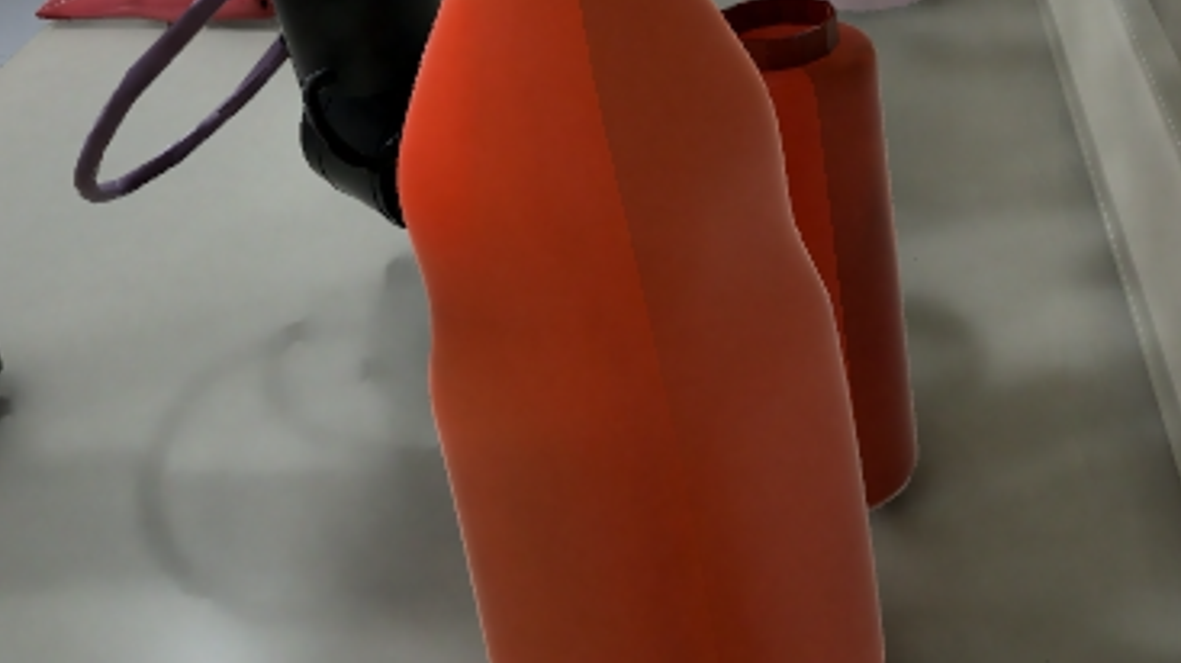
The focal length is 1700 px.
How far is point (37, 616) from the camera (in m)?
0.514
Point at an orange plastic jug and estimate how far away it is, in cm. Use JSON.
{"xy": [561, 27], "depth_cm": 32.8}
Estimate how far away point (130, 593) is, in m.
0.517
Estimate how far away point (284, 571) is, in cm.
51.6
